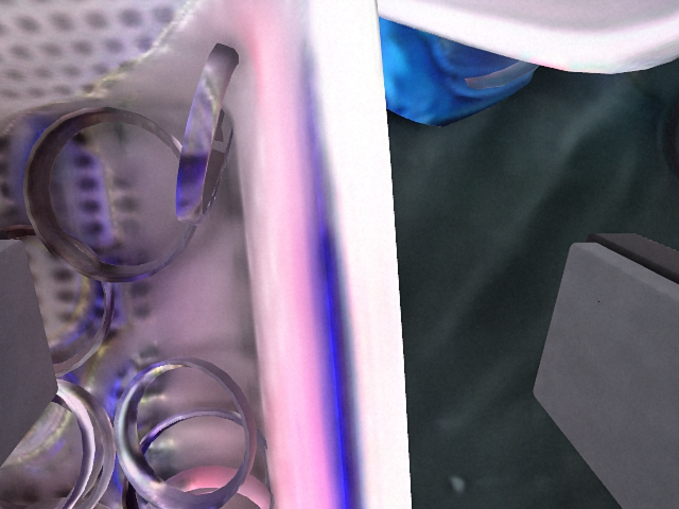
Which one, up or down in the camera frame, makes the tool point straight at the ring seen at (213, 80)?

Up, toward the ring seen at (213, 80).

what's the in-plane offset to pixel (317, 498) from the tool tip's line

Move the gripper 0.007 m right and 0.083 m down.

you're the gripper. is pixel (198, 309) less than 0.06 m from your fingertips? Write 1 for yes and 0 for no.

0

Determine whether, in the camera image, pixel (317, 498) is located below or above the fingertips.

In the camera image, pixel (317, 498) is below the fingertips.

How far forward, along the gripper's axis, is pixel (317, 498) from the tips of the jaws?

0.037 m more.

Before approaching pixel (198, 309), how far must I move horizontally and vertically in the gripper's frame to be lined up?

The alignment correction needed for pixel (198, 309) in gripper coordinates is 0.045 m left and 0.066 m down.

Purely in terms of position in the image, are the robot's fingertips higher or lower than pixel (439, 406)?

The robot's fingertips are higher in the image.

